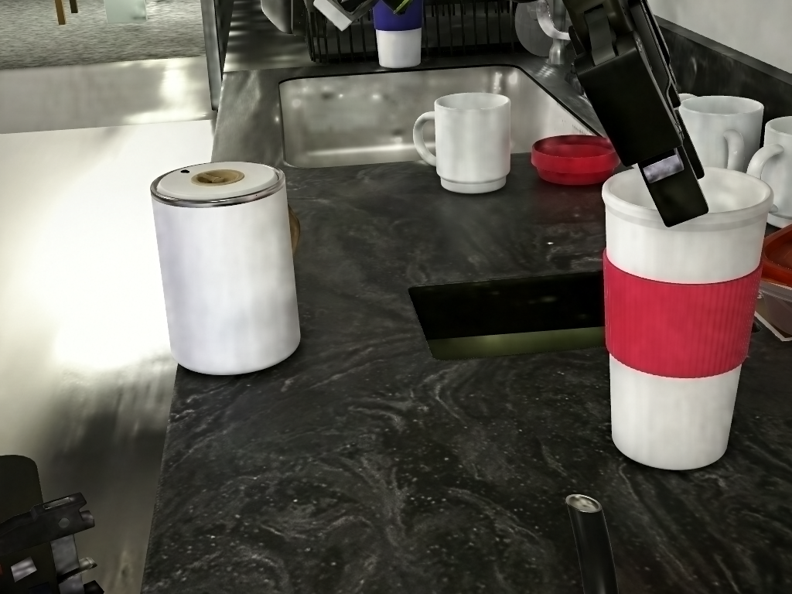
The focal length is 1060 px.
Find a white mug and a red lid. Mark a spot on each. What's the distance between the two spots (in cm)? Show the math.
White mug: at (475, 155), depth ≈ 107.0 cm
Red lid: at (565, 153), depth ≈ 116.9 cm
Offset across the image ≈ 10.9 cm
Depth offset = 116.9 − 107.0 = 9.9 cm
Total distance = √(offset across the image² + depth offset²) = √(10.9² + 9.9²) = 14.7 cm
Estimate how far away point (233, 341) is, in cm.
72.7
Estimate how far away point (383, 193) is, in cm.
110.8
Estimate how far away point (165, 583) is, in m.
0.535
